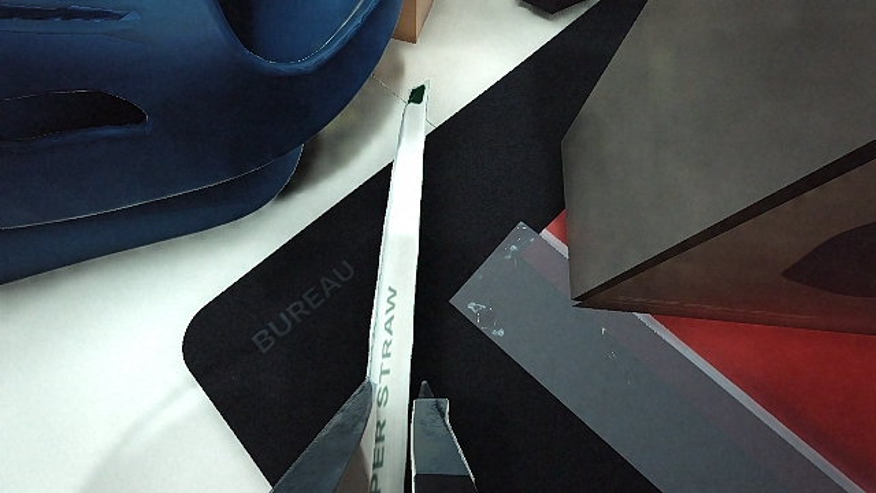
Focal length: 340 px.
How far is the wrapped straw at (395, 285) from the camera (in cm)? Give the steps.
Physical span ≈ 1.3 cm
Edges: (376, 284), (415, 287)
Span in the image = √((415 − 376)² + (287 − 284)²) = 39 px
Depth = focal length × physical span / span in the image = 340 × 1.3 / 39 = 11.3 cm
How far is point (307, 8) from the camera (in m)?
0.115
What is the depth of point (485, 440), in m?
0.114
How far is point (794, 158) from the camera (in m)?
0.055
